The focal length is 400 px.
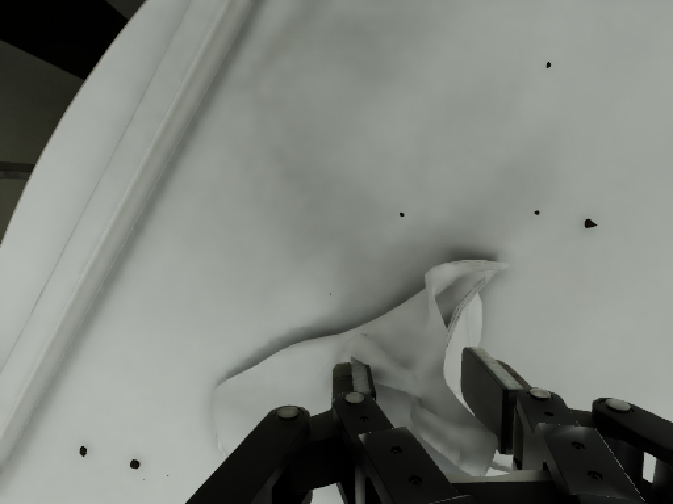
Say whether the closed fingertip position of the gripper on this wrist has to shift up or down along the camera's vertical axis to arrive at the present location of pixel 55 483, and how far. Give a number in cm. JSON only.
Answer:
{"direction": "down", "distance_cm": 8.1}

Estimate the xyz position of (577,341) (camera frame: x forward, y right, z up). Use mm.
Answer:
(214, 128, -48)

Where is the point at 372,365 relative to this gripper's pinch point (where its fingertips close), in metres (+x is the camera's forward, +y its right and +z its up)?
(-0.020, -0.018, 0.008)

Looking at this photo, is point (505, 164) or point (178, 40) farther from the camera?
point (505, 164)

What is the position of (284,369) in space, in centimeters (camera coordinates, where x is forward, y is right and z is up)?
(19.5, -2.5, -5.7)

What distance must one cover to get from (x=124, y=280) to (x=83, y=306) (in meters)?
0.02

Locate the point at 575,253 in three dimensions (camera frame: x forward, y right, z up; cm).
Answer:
(20.7, 12.3, -0.1)

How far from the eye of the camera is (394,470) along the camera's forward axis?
0.08m

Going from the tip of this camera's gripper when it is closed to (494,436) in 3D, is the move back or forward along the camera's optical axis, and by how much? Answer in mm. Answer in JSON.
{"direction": "back", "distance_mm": 35}

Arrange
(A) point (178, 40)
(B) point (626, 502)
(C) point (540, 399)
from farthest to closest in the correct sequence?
(A) point (178, 40), (C) point (540, 399), (B) point (626, 502)

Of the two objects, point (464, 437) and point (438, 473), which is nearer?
point (438, 473)

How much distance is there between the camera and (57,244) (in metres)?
0.21

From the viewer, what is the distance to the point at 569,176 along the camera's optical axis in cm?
20.1

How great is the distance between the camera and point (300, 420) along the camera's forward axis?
0.11m

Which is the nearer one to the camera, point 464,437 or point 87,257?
point 464,437

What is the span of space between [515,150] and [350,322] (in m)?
0.12

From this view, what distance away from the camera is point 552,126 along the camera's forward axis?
19.8 cm

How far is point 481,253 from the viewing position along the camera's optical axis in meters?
0.21

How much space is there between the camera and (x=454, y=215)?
0.668 ft

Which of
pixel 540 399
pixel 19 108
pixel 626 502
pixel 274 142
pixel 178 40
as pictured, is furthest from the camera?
pixel 19 108

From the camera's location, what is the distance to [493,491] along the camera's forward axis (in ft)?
0.27

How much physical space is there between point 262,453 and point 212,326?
127 mm

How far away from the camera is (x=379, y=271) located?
0.21 metres

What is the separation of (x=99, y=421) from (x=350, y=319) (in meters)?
0.15

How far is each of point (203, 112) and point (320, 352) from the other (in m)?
0.13

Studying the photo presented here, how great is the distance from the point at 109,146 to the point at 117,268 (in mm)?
62

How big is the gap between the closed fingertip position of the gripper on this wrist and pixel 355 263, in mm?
65
